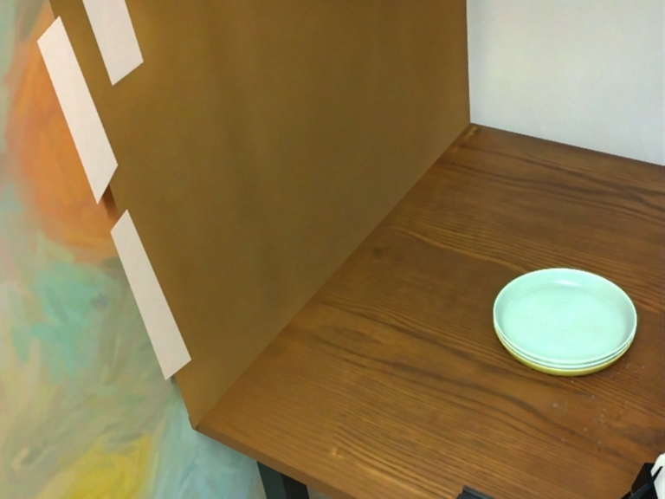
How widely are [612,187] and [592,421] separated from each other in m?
0.496

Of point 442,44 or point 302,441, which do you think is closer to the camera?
point 302,441

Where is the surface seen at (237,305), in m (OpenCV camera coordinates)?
(-0.125, 0.074, 1.138)

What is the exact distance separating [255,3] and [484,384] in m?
0.556

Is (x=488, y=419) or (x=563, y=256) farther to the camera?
(x=563, y=256)

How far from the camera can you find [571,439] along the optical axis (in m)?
1.042

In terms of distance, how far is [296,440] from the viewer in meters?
1.089

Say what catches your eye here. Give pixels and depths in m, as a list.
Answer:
- yellow plate [564, 373]: 1.104 m
- pale green plate [583, 324]: 1.162 m

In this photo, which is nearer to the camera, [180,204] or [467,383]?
[180,204]

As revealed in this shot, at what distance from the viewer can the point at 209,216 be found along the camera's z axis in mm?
1040

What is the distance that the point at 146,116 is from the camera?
0.903 meters

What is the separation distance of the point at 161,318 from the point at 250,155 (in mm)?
230

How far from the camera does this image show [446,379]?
44.81 inches

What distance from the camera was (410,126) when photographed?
1.422 m

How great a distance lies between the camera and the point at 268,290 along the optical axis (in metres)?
1.192

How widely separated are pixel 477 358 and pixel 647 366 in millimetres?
216

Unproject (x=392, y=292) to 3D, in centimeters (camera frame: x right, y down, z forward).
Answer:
(8.9, 6.4, 128.2)

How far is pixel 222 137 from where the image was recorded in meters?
1.018
